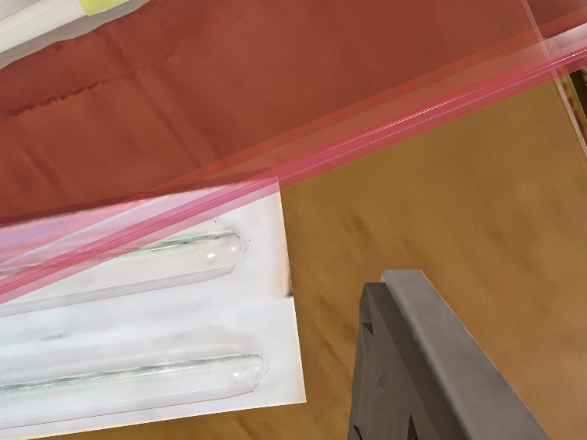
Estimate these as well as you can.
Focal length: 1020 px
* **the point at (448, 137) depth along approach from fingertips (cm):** 9.6
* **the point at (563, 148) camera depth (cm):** 19.6
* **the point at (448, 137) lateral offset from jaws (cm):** right by 5.7
